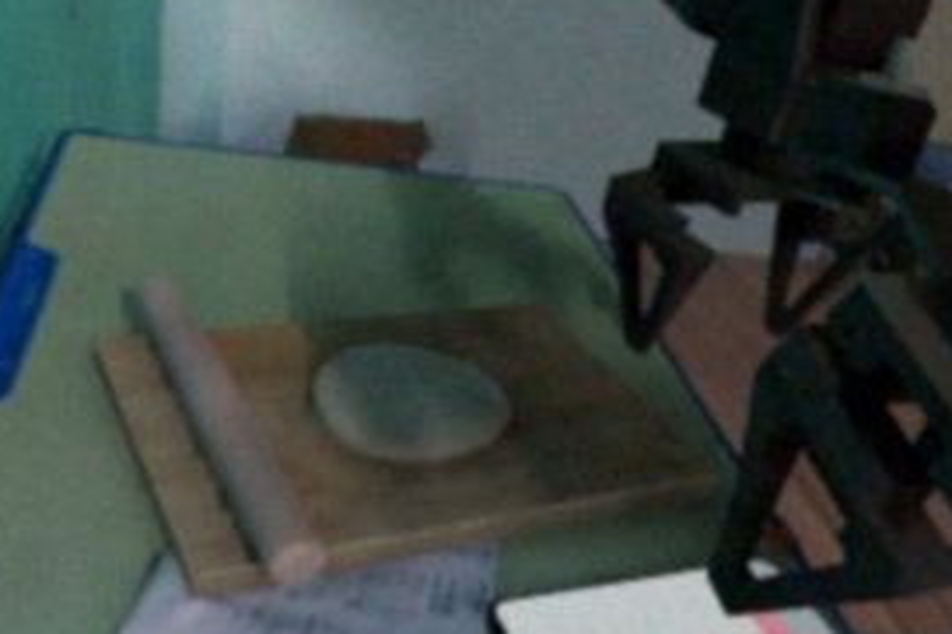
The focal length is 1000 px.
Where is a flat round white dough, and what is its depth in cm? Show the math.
Pixel: (400, 380)
Endpoints: (311, 393), (510, 415)
Size in pixels = sqrt((510 - 311)^2 + (415 - 393)^2) = 200 px
Physical size: about 10.9 cm
Distance from the camera = focal length * physical size / size in pixels = 1000 * 10.9 / 200 = 54.5 cm
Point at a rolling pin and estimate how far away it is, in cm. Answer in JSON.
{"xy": [246, 457], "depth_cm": 44.9}
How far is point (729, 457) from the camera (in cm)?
60.3
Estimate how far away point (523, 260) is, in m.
0.793
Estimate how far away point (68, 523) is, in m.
0.458
